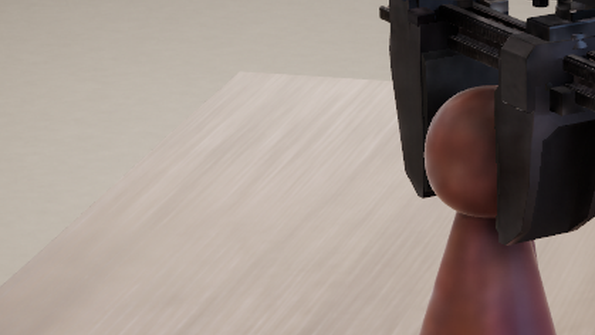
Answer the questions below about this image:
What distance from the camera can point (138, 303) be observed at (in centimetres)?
82.0

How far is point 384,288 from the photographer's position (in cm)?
82.9

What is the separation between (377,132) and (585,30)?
1.376 ft

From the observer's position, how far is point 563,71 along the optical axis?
22.60 inches

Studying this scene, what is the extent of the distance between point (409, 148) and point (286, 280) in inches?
8.48

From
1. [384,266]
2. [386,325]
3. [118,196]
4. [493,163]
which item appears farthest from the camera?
[118,196]

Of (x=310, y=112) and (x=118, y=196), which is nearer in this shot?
(x=118, y=196)

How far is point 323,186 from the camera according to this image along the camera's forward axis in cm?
93.0

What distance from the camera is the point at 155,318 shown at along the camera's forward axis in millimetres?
806

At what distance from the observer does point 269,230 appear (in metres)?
0.885

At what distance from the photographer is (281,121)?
100.9cm

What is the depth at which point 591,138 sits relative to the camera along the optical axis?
1.941 feet

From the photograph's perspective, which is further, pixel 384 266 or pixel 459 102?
pixel 384 266

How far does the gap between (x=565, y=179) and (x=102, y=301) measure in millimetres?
261

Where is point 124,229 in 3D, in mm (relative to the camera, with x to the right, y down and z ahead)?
(-61, 22, 888)

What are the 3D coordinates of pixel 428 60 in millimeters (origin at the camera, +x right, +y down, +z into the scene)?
(32, -26, 614)

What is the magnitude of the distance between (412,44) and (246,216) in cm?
29.0

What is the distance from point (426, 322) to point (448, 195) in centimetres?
3.6

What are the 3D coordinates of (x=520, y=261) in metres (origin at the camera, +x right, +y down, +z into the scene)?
(0.054, 0.023, 0.611)

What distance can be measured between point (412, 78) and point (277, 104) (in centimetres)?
41.3

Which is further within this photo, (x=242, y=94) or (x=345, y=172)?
(x=242, y=94)

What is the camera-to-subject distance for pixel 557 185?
0.596 meters

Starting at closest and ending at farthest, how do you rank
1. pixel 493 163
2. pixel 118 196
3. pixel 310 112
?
pixel 493 163, pixel 118 196, pixel 310 112
